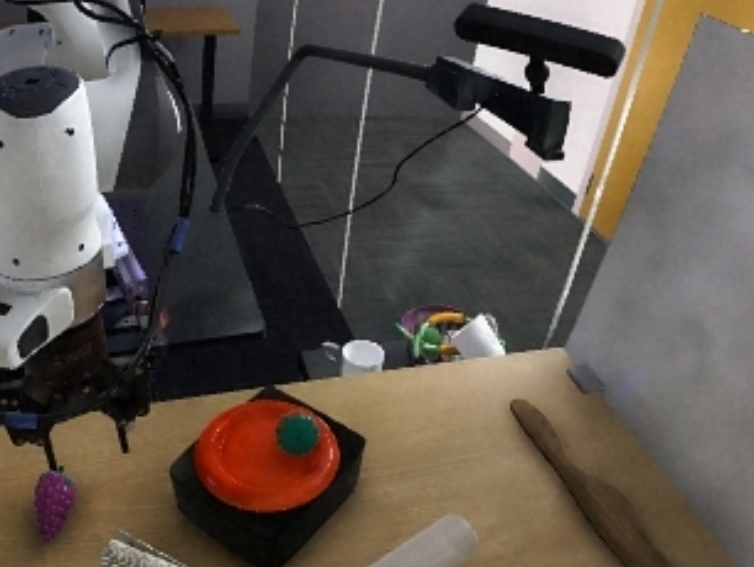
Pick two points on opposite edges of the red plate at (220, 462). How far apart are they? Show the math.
Real size ≈ 14.4 cm
Edge pixels: (195, 456), (339, 456)
Apparent size = 339 - 195 = 144 px
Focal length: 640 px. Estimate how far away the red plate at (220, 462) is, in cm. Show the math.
Distance from the camera = focal length · real size / apparent size = 640 · 14.4 / 144 = 64.0 cm
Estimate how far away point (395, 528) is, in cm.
67.1
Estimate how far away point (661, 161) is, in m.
0.78
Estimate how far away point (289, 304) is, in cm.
225.1
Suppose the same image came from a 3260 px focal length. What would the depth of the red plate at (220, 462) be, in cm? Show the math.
Distance from the camera = focal length · real size / apparent size = 3260 · 14.4 / 144 = 326.0 cm
